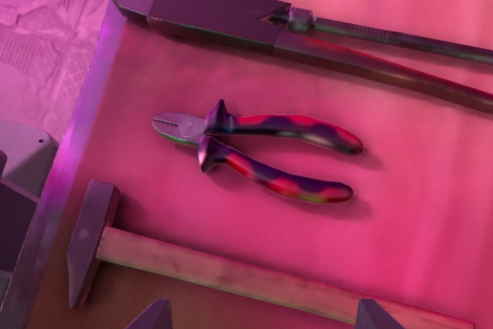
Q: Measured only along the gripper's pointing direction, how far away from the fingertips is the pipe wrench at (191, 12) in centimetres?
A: 31.0
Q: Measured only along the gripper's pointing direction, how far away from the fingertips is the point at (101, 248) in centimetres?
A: 18.9
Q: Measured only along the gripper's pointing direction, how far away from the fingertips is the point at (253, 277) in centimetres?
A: 17.8
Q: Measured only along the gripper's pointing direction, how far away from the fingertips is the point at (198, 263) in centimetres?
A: 18.3
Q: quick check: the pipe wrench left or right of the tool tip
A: left
